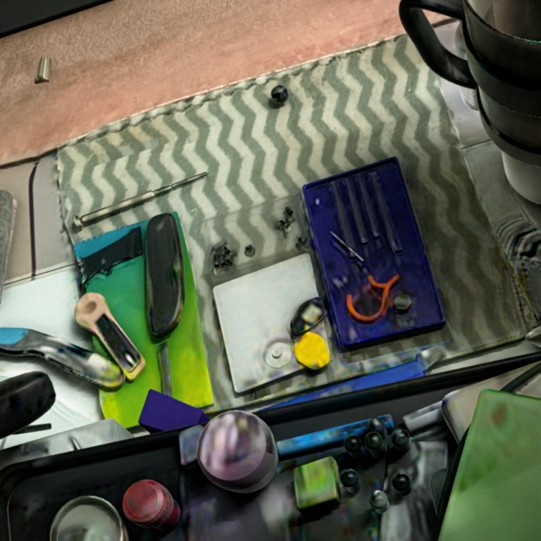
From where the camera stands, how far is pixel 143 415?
1.940 ft

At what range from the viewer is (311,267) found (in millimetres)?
692

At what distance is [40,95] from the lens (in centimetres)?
81.6

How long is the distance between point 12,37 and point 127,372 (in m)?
0.32

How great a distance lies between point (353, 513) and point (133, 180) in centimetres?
33.5

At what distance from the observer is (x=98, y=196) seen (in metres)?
0.76

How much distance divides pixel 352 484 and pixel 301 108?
331 millimetres

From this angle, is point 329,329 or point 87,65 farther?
point 87,65

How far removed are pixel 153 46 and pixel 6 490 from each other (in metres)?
0.39

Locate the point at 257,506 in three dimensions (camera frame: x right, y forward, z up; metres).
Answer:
(-0.007, 0.535, -0.121)

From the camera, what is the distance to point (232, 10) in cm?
80.9

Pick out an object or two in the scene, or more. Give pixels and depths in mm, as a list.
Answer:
- shiny round container (242, 446): 511 mm
- flat white square (249, 315): 687 mm
- black folding knife (165, 283): 705 mm

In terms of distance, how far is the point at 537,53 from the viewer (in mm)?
515

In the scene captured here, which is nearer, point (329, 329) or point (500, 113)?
point (500, 113)

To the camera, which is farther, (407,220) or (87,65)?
(87,65)

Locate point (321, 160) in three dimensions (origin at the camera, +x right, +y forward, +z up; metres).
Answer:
(0.036, 0.733, 0.077)

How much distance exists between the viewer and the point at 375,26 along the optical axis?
77.2cm

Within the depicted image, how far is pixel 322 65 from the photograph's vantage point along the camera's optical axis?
768 mm
